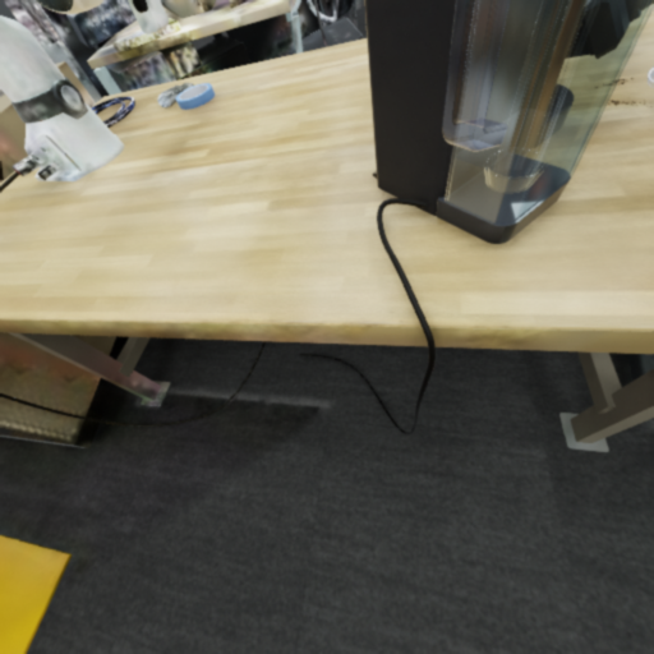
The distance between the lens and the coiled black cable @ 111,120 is 82.9 cm.
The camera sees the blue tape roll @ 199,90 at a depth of 80.9 cm.
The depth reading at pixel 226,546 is 84.3 cm.
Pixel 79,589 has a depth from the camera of 85.9 cm.
